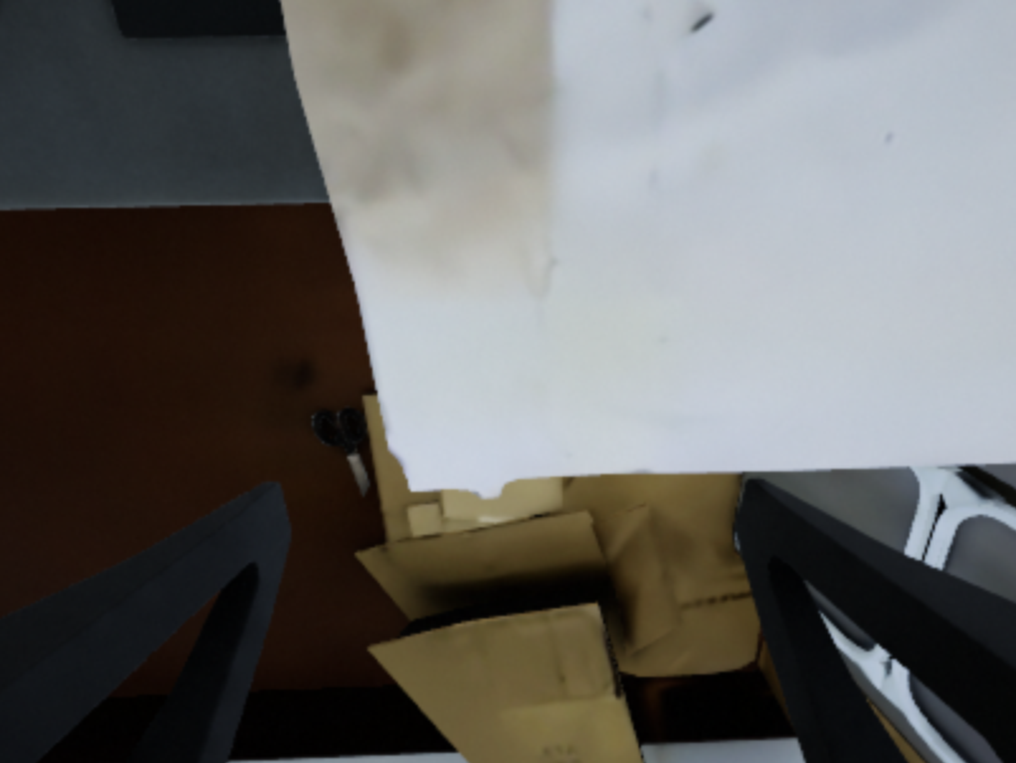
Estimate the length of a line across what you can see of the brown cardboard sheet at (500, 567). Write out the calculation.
Real size ≈ 40.6 cm
Edges: (368, 567), (607, 567)
Size in the image = 607 - 368 = 239 px
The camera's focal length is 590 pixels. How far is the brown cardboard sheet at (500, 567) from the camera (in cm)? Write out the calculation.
Depth = focal length * real size / size in the image = 590 * 40.6 / 239 = 100.2 cm
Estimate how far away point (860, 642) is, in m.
0.738
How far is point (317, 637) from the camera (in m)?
1.090
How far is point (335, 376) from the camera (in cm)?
83.4
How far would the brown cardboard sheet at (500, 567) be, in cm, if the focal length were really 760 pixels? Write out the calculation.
Depth = focal length * real size / size in the image = 760 * 40.6 / 239 = 129.1 cm
